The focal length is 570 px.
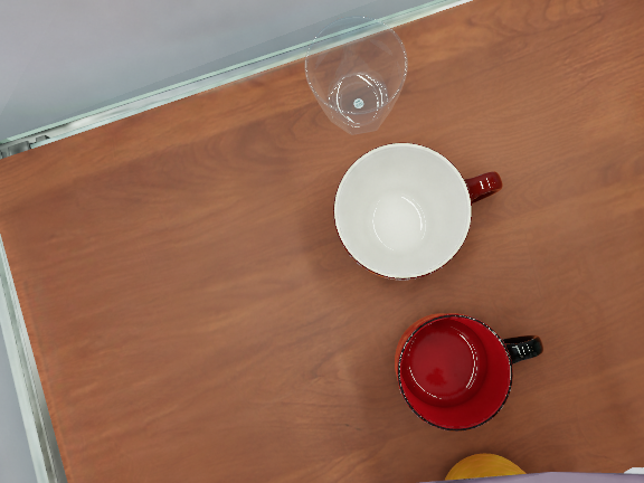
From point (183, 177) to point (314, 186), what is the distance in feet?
0.419

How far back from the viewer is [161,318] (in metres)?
0.545

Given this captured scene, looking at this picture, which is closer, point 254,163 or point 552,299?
point 552,299

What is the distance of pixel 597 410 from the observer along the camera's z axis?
50.1 centimetres

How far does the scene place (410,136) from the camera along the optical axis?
543 mm

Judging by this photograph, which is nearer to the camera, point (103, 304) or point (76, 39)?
point (76, 39)

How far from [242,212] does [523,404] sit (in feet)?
1.039

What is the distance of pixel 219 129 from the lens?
1.839 feet

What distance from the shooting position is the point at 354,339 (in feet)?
1.729

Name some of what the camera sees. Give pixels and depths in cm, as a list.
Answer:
- red cup (451, 394): 50.6 cm
- clear cup (341, 77): 54.0 cm

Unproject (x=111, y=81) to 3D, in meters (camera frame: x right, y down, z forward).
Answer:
(-0.215, -0.164, 0.592)

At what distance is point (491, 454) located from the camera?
49.5cm

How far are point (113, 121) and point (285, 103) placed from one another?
0.180m

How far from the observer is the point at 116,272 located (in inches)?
21.80

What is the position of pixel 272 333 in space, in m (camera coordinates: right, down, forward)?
(-0.046, 0.086, 0.534)

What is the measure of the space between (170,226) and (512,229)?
32.6 cm

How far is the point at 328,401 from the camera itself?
523mm
